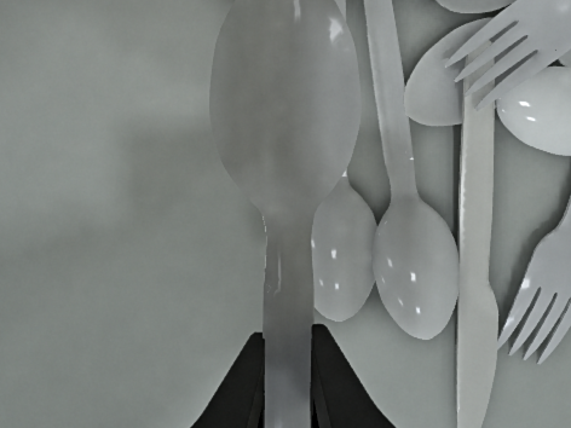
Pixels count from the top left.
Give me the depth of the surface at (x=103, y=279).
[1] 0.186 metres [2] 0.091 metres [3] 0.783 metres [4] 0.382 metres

1

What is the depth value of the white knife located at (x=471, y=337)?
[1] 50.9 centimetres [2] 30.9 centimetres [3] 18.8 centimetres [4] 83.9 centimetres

3

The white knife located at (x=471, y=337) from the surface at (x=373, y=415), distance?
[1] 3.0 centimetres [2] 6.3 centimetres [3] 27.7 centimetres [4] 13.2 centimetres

4

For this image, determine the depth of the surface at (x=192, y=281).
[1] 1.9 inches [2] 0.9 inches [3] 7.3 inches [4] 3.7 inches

3

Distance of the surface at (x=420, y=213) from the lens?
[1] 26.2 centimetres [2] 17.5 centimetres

2

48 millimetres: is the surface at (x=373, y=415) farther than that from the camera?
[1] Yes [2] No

1

